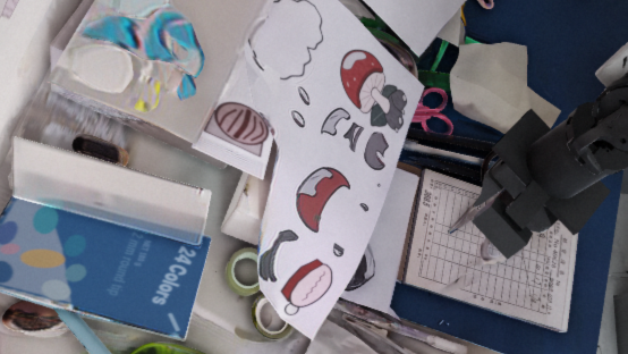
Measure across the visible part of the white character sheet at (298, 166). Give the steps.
Physical span: about 27.4 cm
Edges: (258, 282), (352, 14)
Span in the image = sqrt((352 - 258)^2 + (282 - 14)^2) = 284 px
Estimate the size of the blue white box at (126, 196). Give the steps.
Physical span: about 17.3 cm
Edges: (12, 165), (206, 219)
Span in the image = sqrt((206 - 12)^2 + (219 - 165)^2) = 201 px
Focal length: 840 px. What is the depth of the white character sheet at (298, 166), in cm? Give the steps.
Distance = focal length * physical span / span in the image = 840 * 27.4 / 284 = 81.0 cm
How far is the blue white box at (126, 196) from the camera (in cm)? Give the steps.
Distance = focal length * physical span / span in the image = 840 * 17.3 / 201 = 72.3 cm
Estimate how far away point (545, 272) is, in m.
0.856
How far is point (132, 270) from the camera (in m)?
0.734
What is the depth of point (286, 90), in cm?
75.9
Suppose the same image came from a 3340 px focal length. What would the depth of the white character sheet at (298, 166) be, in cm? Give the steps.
Distance = focal length * physical span / span in the image = 3340 * 27.4 / 284 = 322.2 cm
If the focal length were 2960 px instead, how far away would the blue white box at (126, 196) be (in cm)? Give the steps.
Distance = focal length * physical span / span in the image = 2960 * 17.3 / 201 = 254.8 cm
